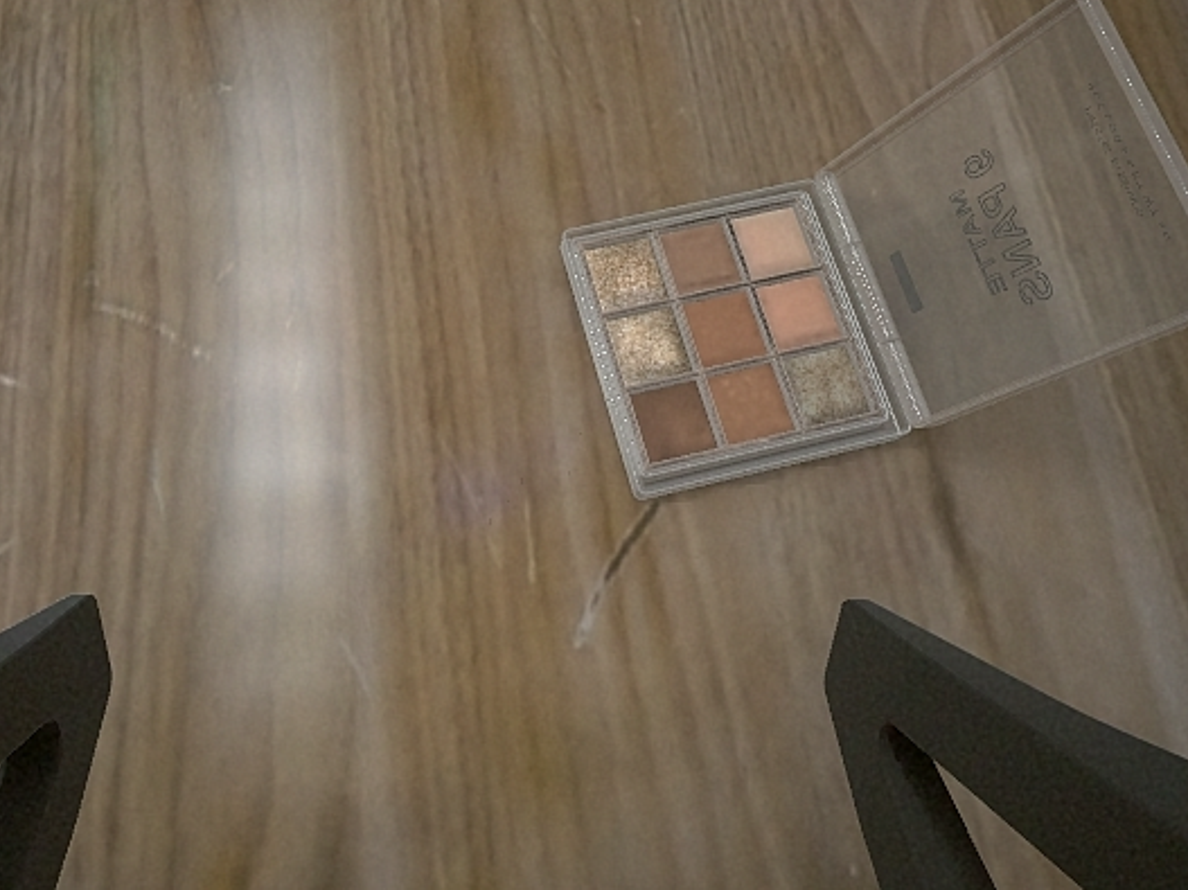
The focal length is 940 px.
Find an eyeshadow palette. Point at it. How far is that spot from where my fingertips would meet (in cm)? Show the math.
Where the fingertips would meet: pixel (471, 636), depth ≈ 11.6 cm
Eyeshadow palette: pixel (699, 359), depth ≈ 22.1 cm
Ahead = object depth - fingertip depth = 22.1 - 11.6 = 10.5 cm
Right of the fingertips ≈ 5.4 cm
Down from the fingertips ≈ -3.9 cm
Distance = √(ahead² + right² + down²) = √(10.5² + 5.4² + (-3.9)²) = 12.4 cm
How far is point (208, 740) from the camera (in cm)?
20.0
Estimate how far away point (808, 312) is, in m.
0.225
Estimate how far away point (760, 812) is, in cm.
19.8
